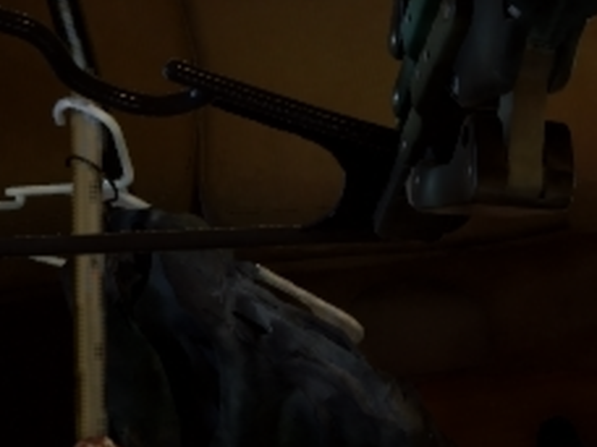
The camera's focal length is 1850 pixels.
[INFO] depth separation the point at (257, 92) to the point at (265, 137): 4.5 feet
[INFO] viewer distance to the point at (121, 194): 4.8 feet
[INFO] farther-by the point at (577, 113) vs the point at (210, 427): 0.8 feet
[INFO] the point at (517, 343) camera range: 7.1 feet
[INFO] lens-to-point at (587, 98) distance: 6.3 feet
